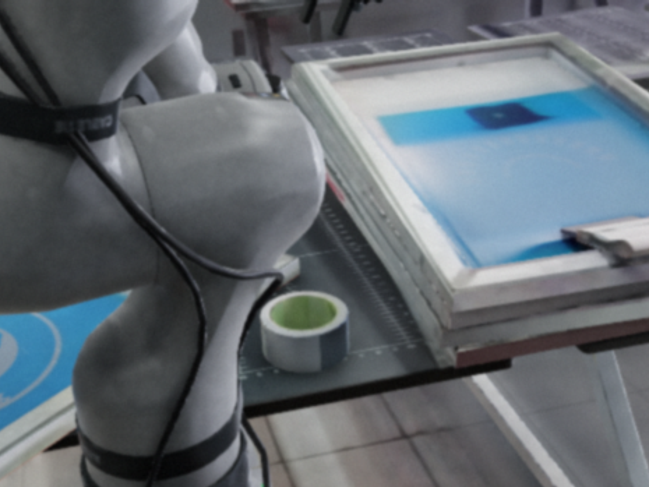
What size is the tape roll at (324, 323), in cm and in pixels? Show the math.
Physical size ≈ 9.9 cm
Edges: (260, 332), (348, 332)
Apparent size = 348 - 260 = 88 px
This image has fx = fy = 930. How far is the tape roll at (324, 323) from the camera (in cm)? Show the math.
Distance from the camera = focal length × physical size / apparent size = 930 × 9.9 / 88 = 104.6 cm
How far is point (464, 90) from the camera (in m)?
1.438
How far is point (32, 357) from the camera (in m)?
1.101
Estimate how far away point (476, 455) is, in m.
2.115
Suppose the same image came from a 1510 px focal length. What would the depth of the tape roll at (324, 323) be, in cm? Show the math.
Distance from the camera = focal length × physical size / apparent size = 1510 × 9.9 / 88 = 169.9 cm
